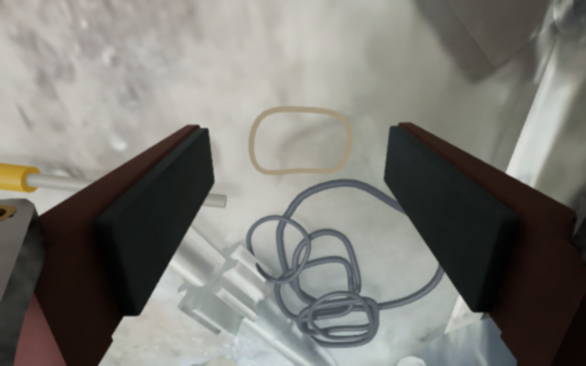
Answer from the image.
Which one's further back, the long steel gear shaft @ (207, 296) or the point at (403, 131)? Return JSON.
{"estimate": "long steel gear shaft @ (207, 296)"}
Which one's further back, the point at (261, 116) or the point at (450, 217)? Return JSON.
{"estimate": "point at (261, 116)"}
Which one's further back, the tan ring @ (344, 121) or the point at (91, 298)? Return JSON.
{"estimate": "tan ring @ (344, 121)"}
Which one's further back, the point at (453, 347) or the point at (78, 179)? Return JSON.
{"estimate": "point at (453, 347)"}
From this vantage point, how far off is the point at (242, 313), in m? Round it. Return JSON.
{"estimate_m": 0.14}
How far is the tan ring @ (344, 121) located from the point at (242, 313), in m? Round it. Return JSON.
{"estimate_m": 0.09}
